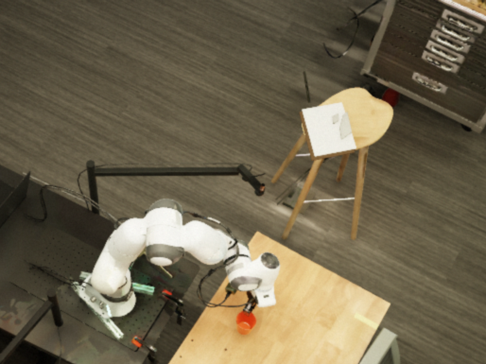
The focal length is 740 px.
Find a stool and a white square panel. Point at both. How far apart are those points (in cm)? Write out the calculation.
Stool: pixel (375, 120), depth: about 332.9 cm
White square panel: pixel (333, 127), depth: about 327.7 cm
Gap across the image: about 20.9 cm
Depth gap = 332.9 - 327.7 = 5.2 cm
Distance = sqrt(gap across the image^2 + depth gap^2) = sqrt(20.9^2 + 5.2^2) = 21.5 cm
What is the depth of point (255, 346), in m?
2.83
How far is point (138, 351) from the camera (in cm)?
282.9
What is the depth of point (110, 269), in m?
2.52
